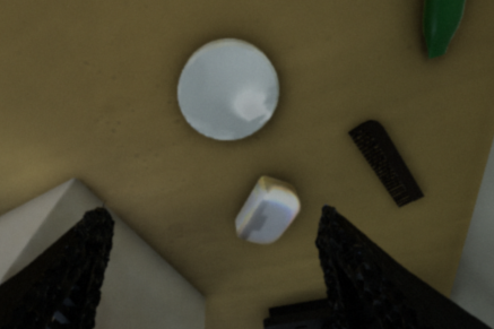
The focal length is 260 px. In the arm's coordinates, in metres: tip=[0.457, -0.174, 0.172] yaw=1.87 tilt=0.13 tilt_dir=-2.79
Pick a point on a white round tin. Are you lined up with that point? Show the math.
White round tin: at (223, 93)
Where the gripper would land: (214, 127)
Offset right in the image ≈ 0.005 m
Offset up in the image ≈ 0.024 m
Image right, in the arm's axes = (cos(yaw), sin(yaw)) = (cos(1.87), sin(1.87)) = (-0.295, 0.956)
Image up, in the arm's axes = (-sin(yaw), cos(yaw)) = (-0.956, -0.295)
Move = offset right × image right + offset up × image up = 0.005 × (-0.295, 0.956) + 0.024 × (-0.956, -0.295) = (-0.024, -0.002) m
Goal = tip + move = (0.457, -0.174) + (-0.024, -0.002) = (0.433, -0.176) m
Distance to move = √((-0.024)² + (-0.002)²) = 0.024 m
Lined up (within 0.02 m)? 0.024 ≥ 0.02, so no
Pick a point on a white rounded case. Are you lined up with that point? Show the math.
White rounded case: at (263, 225)
Where the gripper would land: (214, 127)
Offset right in the image ≈ 0.041 m
Offset up in the image ≈ -0.085 m
Image right, in the arm's axes = (cos(yaw), sin(yaw)) = (cos(1.87), sin(1.87)) = (-0.295, 0.956)
Image up, in the arm's axes = (-sin(yaw), cos(yaw)) = (-0.956, -0.295)
Move = offset right × image right + offset up × image up = 0.041 × (-0.295, 0.956) + (-0.085) × (-0.956, -0.295) = (0.069, 0.064) m
Goal = tip + move = (0.457, -0.174) + (0.069, 0.064) = (0.526, -0.110) m
Distance to move = √(0.069² + 0.064²) = 0.094 m
Lined up (within 0.02 m)? 0.094 ≥ 0.02, so no
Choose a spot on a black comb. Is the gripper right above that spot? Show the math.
Black comb: at (396, 163)
Where the gripper would land: (214, 127)
Offset right in the image ≈ 0.142 m
Offset up in the image ≈ -0.038 m
Image right, in the arm's axes = (cos(yaw), sin(yaw)) = (cos(1.87), sin(1.87)) = (-0.295, 0.956)
Image up, in the arm's axes = (-sin(yaw), cos(yaw)) = (-0.956, -0.295)
Move = offset right × image right + offset up × image up = 0.142 × (-0.295, 0.956) + (-0.038) × (-0.956, -0.295) = (-0.006, 0.147) m
Goal = tip + move = (0.457, -0.174) + (-0.006, 0.147) = (0.451, -0.027) m
Distance to move = √((-0.006)² + 0.147²) = 0.147 m
Lined up (within 0.02 m)? 0.147 ≥ 0.02, so no
